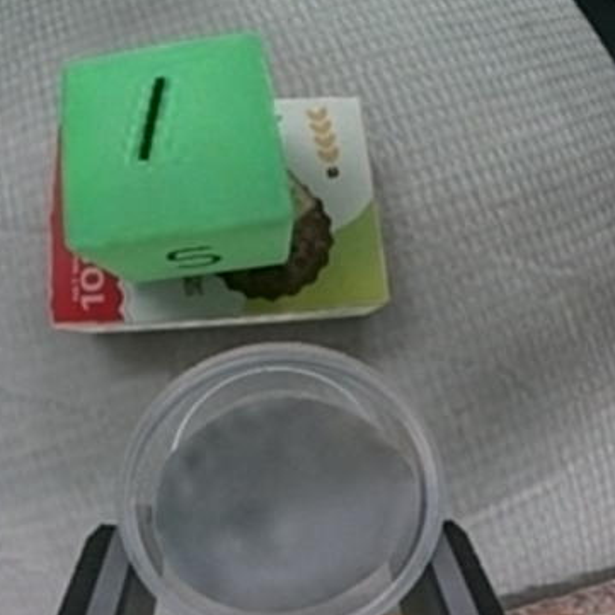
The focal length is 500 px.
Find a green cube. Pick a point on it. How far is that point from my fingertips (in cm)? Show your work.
Where the fingertips would meet: at (277, 544), depth ≈ 10.0 cm
Green cube: at (179, 155), depth ≈ 15.0 cm
Forward = object depth − fingertip depth = 15.0 − 10.0 = 5.0 cm
Right of the fingertips ≈ -2.9 cm
Down from the fingertips ≈ -9.5 cm
Total distance = √(forward² + right² + down²) = √(5.0² + (-2.9)² + (-9.5)²) = 11.1 cm
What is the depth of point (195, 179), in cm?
14.8
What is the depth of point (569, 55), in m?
0.288
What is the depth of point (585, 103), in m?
0.280
